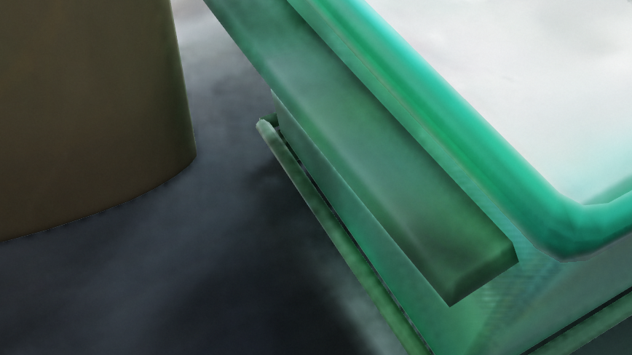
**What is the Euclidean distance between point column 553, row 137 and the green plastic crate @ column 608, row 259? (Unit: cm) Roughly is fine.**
About 11 cm.

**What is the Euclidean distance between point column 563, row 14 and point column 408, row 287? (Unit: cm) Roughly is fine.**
About 34 cm.

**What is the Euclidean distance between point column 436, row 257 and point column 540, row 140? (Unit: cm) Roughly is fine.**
About 16 cm.

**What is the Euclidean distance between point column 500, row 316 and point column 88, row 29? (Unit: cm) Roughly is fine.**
About 56 cm.

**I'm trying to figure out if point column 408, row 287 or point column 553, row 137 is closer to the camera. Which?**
Point column 553, row 137.

